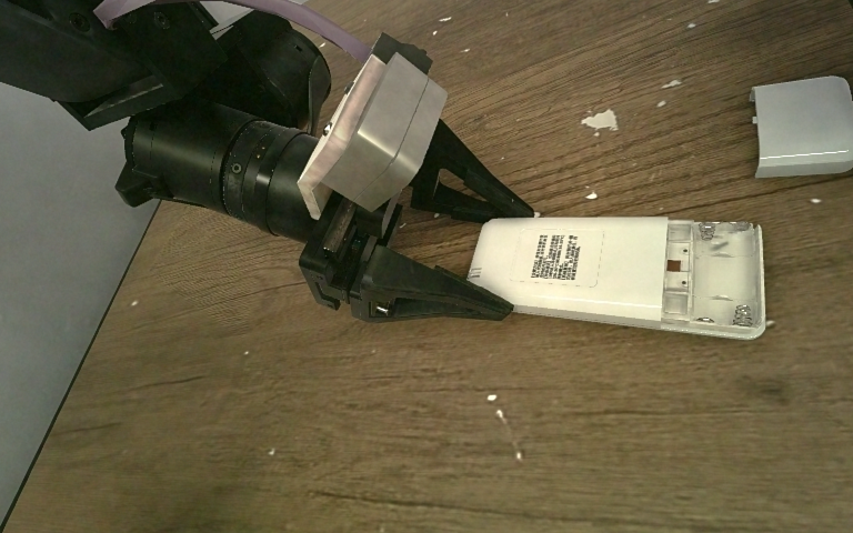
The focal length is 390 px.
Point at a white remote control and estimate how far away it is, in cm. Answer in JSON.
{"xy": [630, 282], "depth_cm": 17.6}
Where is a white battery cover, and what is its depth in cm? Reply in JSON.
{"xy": [811, 142], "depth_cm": 17.8}
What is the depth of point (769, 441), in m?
0.147
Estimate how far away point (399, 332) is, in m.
0.241
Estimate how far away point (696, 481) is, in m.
0.150
